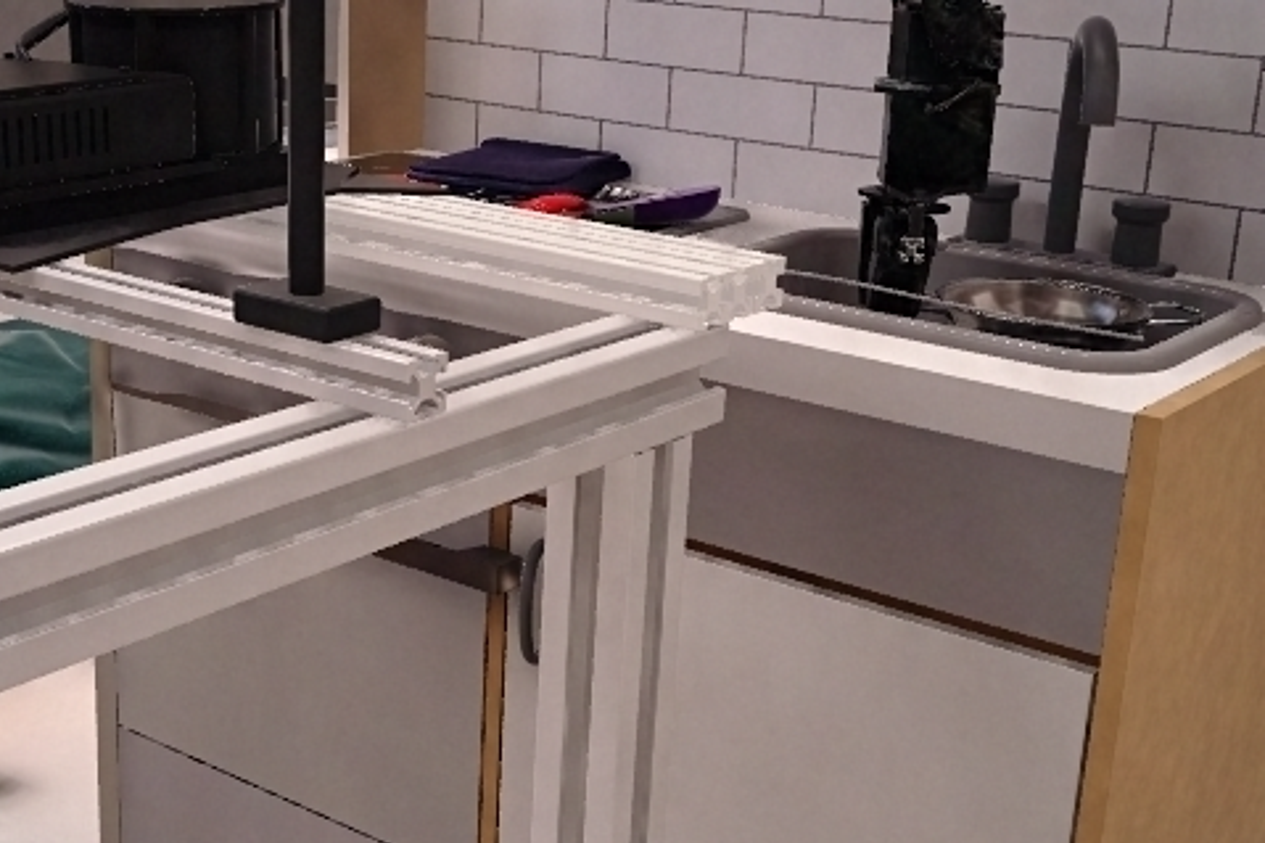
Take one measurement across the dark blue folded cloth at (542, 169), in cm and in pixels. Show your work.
Real size ≈ 11.0 cm
Opposite edges: (438, 157), (617, 179)
Apparent size = √((617 - 438)² + (179 - 157)²) = 180 px
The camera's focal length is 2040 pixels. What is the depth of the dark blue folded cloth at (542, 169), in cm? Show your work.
Depth = focal length × real size / apparent size = 2040 × 11.0 / 180 = 124.7 cm
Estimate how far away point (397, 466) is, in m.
0.643
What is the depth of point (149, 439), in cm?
118.7
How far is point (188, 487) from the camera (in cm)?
57.8
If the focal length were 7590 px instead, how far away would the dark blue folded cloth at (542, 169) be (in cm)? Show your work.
Depth = focal length × real size / apparent size = 7590 × 11.0 / 180 = 463.8 cm
